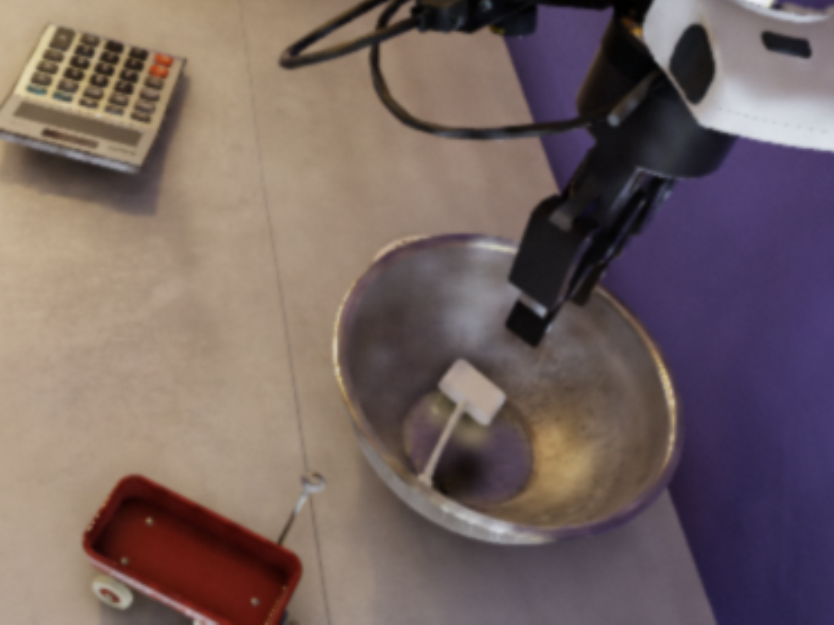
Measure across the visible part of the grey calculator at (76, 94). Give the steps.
Physical size ≈ 10.1 cm
Edges: (18, 78), (165, 119)
Apparent size = sqrt((165 - 18)^2 + (119 - 78)^2) = 153 px
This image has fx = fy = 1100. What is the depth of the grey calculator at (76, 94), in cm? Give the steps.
Distance = focal length * physical size / apparent size = 1100 * 10.1 / 153 = 72.6 cm
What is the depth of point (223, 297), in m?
0.683
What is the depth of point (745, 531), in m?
0.647
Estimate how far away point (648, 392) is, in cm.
63.0
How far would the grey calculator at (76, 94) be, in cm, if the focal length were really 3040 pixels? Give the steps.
Distance = focal length * physical size / apparent size = 3040 * 10.1 / 153 = 200.7 cm
